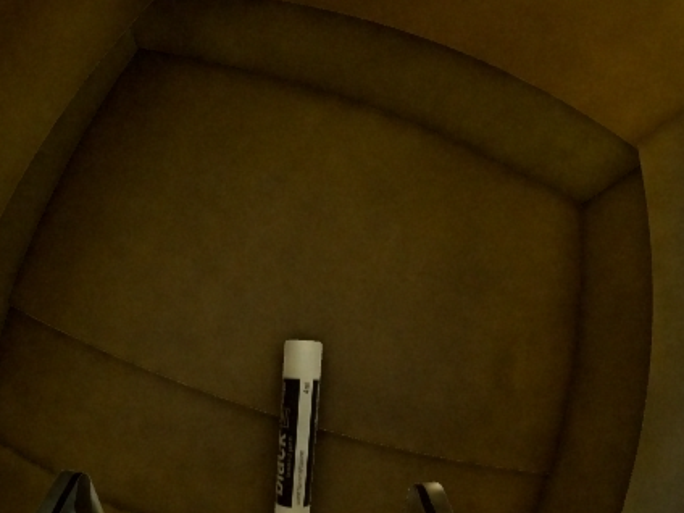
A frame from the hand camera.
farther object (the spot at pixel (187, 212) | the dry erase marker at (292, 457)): The spot at pixel (187, 212).
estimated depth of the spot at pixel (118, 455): 155 mm.
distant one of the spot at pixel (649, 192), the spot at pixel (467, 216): The spot at pixel (467, 216).
